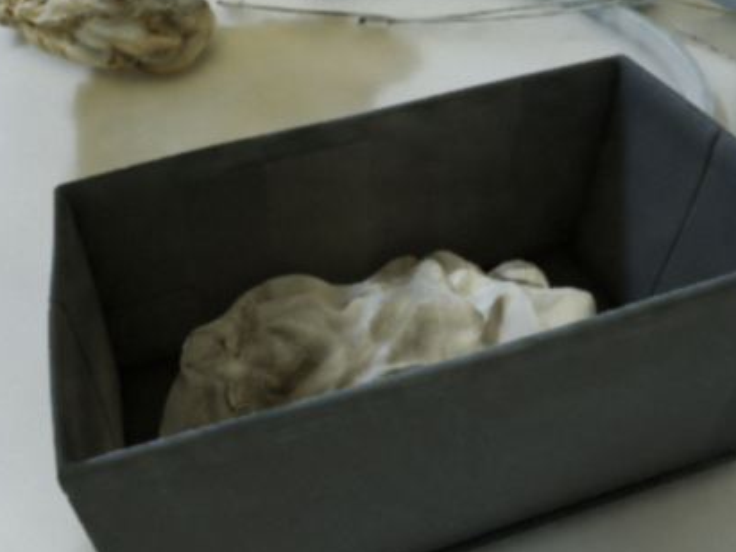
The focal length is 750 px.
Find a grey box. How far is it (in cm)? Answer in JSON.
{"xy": [260, 495], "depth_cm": 25.3}
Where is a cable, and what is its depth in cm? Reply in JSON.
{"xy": [484, 18], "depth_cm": 65.0}
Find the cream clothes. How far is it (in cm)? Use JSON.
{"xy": [165, 33], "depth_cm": 62.3}
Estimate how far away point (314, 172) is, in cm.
36.4
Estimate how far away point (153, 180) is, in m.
0.340
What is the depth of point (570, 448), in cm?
29.5
